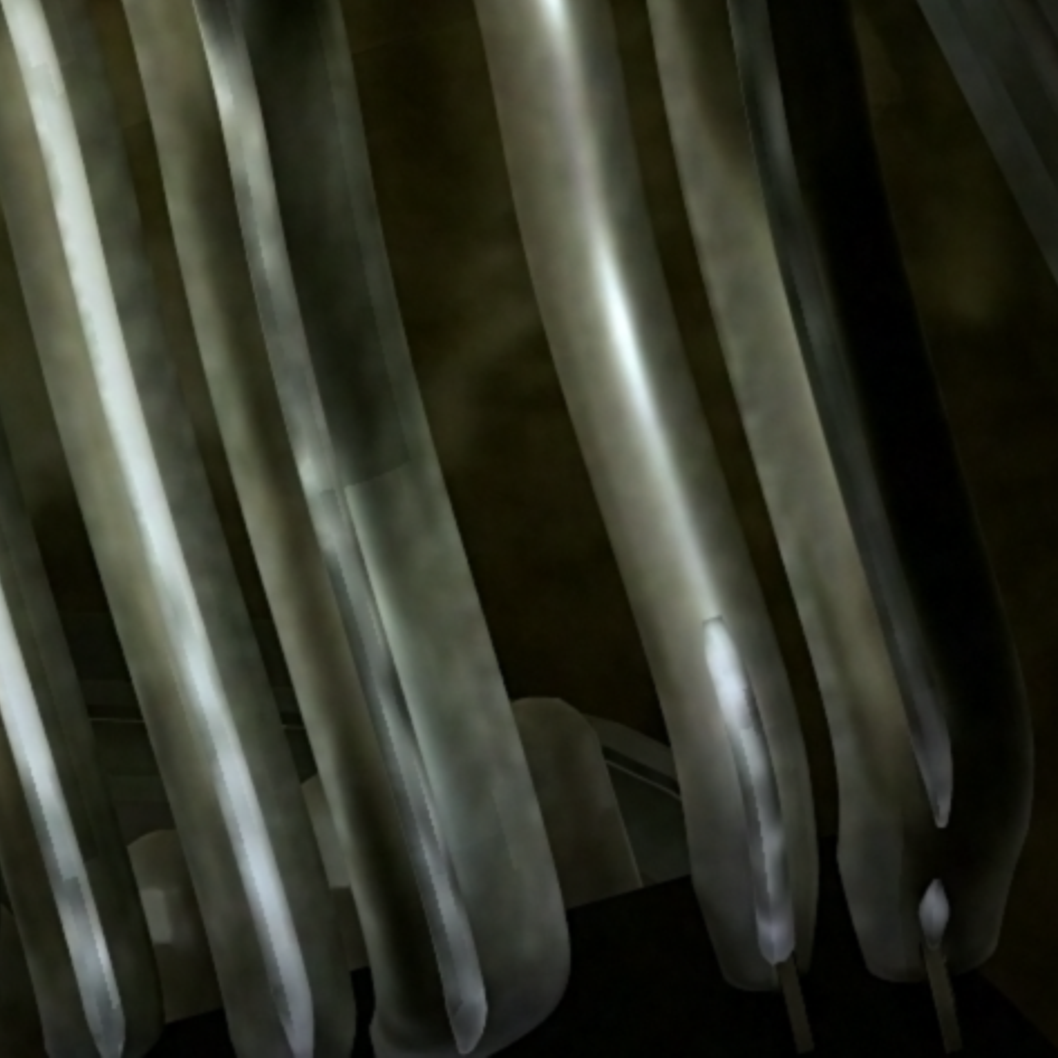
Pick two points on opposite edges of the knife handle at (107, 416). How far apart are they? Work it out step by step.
True size: about 1.2 cm
Opposite edges: (58, 430), (183, 396)
Size in the image = sqrt((183 - 58)^2 + (430 - 396)^2) = 130 px
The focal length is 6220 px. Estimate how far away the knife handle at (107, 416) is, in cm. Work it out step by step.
Depth = focal length * true size / size in the image = 6220 * 1.2 / 130 = 57.4 cm
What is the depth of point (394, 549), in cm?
52.0
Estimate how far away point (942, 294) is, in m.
0.860
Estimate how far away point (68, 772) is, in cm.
55.5
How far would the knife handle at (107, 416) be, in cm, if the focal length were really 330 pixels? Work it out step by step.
Depth = focal length * true size / size in the image = 330 * 1.2 / 130 = 3.0 cm
